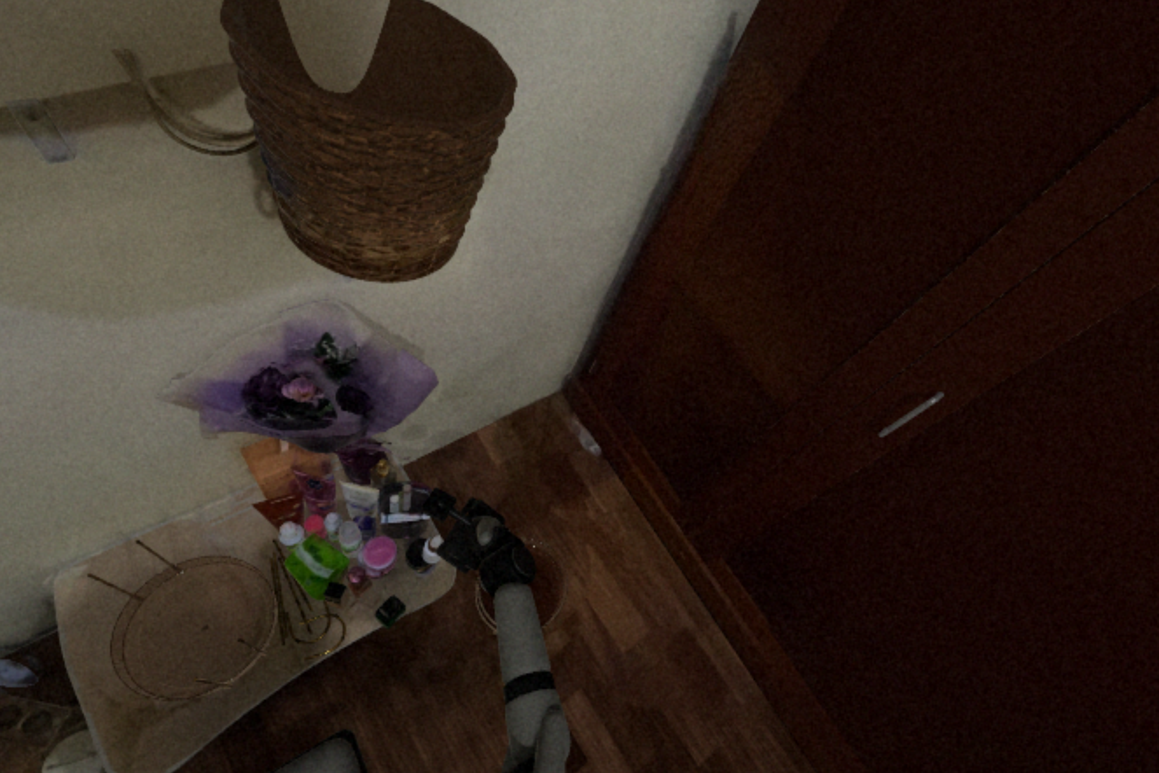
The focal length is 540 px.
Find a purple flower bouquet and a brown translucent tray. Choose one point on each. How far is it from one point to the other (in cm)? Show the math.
Purple flower bouquet: at (299, 366), depth ≈ 90.6 cm
Brown translucent tray: at (194, 630), depth ≈ 99.1 cm
Offset in the image plane ≈ 54.0 cm
Depth offset = 99.1 − 90.6 = 8.5 cm
Straight-line distance = √(offset in the image plane² + depth offset²) = √(54.0² + 8.5²) = 54.7 cm
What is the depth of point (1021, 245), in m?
0.748
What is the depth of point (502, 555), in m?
0.753
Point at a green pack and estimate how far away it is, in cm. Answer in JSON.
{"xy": [315, 564], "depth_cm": 104.4}
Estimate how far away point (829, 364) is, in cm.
104.9
